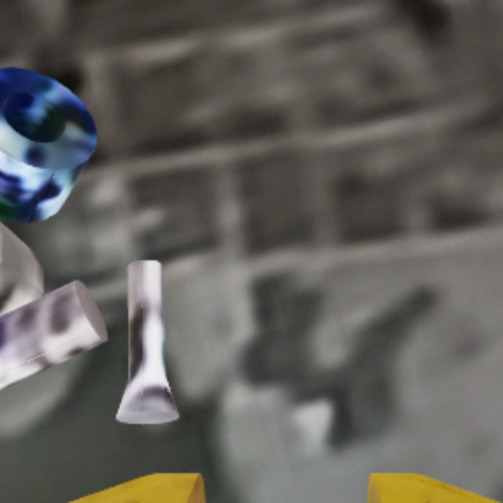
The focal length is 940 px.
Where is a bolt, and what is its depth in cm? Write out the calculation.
Location: (143, 294)
Edge pixels: (147, 260), (147, 423)
Span in pixels = 423 - 260 = 163 px
True span: about 2.3 cm
Depth = focal length * true span / span in pixels = 940 * 2.3 / 163 = 13.3 cm
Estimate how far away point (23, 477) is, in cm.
13.4
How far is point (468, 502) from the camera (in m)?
0.083
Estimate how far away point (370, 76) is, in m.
0.140
